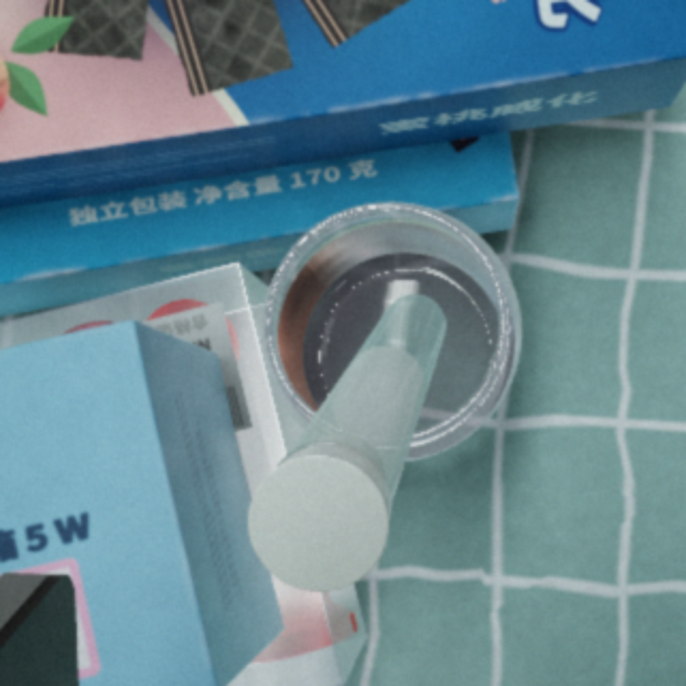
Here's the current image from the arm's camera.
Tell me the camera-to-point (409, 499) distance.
Roughly 15.6 inches.
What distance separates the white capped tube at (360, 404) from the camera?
Somewhere near 8.9 inches.
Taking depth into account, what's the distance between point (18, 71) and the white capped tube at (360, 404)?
I get 5.4 inches.
